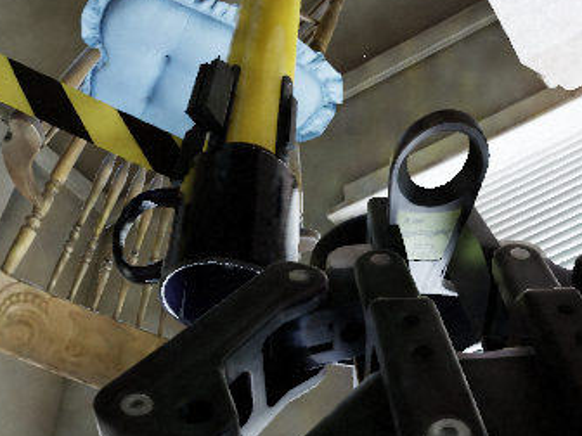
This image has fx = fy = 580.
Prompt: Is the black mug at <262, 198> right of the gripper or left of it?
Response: Left

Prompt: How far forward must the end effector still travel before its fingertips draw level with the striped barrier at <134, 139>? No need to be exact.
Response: Around 26 cm

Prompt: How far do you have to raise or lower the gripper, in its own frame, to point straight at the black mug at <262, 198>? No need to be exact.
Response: 6 cm down

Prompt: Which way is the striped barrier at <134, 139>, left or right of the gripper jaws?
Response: Left

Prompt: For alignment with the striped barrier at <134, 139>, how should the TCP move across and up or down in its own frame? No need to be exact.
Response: 17 cm left, then 5 cm down

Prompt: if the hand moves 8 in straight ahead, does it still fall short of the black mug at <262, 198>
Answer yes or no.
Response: No

